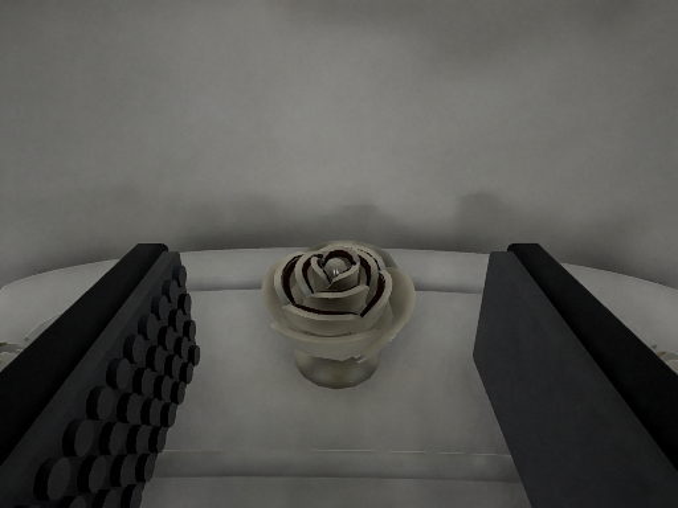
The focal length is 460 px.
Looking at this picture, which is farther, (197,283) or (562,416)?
(197,283)

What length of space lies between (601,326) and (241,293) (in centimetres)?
7.1

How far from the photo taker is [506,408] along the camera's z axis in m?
0.06

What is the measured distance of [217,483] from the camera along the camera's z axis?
0.07 metres

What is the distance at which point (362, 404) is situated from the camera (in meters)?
0.08

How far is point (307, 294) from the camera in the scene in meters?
0.07

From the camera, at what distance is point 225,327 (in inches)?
3.60

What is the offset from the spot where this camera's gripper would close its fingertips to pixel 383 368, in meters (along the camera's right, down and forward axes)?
(0.008, 0.013, 0.010)

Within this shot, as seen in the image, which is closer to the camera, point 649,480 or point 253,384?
point 649,480

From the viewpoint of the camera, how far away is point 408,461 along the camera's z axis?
0.07 m

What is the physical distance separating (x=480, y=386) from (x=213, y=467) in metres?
0.05

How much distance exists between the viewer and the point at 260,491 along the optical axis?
6.6cm

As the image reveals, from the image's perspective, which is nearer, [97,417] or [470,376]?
[97,417]

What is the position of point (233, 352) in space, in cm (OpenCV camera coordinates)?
(-2.0, 1.9, 8.6)

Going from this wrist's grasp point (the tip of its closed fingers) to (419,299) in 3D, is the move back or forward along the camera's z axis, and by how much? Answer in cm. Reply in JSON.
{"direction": "forward", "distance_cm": 2.5}

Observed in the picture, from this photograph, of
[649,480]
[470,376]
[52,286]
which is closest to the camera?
[649,480]

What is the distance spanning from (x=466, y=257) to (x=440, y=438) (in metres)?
0.05

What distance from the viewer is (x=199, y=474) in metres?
0.07

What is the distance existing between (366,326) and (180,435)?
0.114 feet

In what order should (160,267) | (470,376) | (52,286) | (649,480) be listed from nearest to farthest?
(649,480) < (160,267) < (470,376) < (52,286)

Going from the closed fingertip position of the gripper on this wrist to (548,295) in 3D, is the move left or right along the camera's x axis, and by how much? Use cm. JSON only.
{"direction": "right", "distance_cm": 2.5}

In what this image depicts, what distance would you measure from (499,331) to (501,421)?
0.48 inches

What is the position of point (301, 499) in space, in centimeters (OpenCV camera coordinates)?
(-0.5, 3.5, 6.5)

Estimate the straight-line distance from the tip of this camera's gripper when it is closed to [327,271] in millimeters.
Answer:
5

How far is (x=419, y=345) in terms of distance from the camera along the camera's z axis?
0.09m

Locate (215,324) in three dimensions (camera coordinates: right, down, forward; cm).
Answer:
(-2.5, 1.4, 9.2)

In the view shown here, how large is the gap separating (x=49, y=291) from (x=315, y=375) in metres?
0.07
